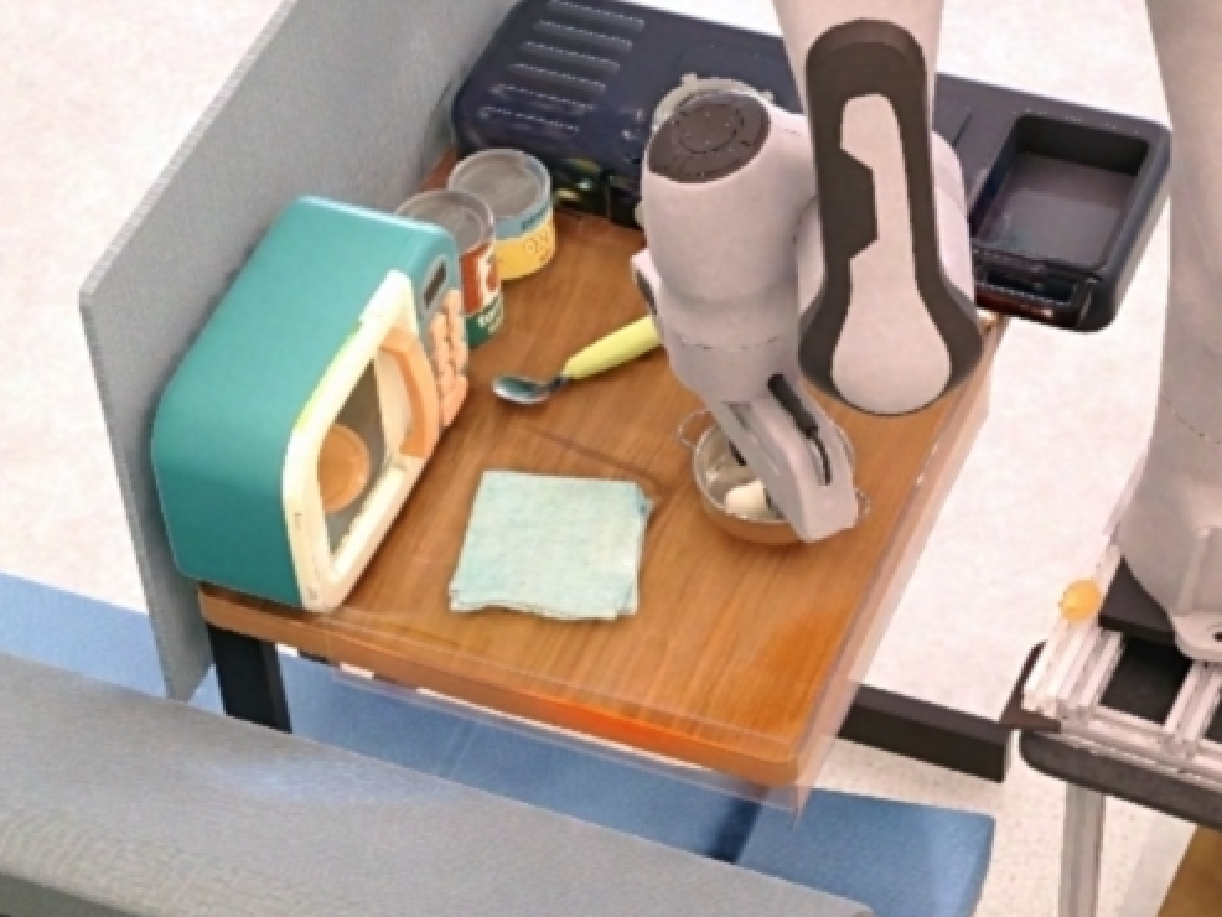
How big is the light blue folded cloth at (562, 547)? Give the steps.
Physical size ≈ 10.9 cm
Endpoints: (464, 539), (641, 555)
Size in pixels = √((641 − 464)² + (555 − 539)²) = 178 px
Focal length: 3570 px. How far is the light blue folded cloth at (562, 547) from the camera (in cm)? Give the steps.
Depth = focal length × physical size ÷ size in pixels = 3570 × 10.9 ÷ 178 = 218.6 cm
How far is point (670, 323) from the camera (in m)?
2.038
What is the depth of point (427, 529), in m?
2.197
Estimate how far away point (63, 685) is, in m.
2.084
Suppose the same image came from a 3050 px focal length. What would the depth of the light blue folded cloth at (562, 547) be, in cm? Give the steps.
Depth = focal length × physical size ÷ size in pixels = 3050 × 10.9 ÷ 178 = 186.8 cm
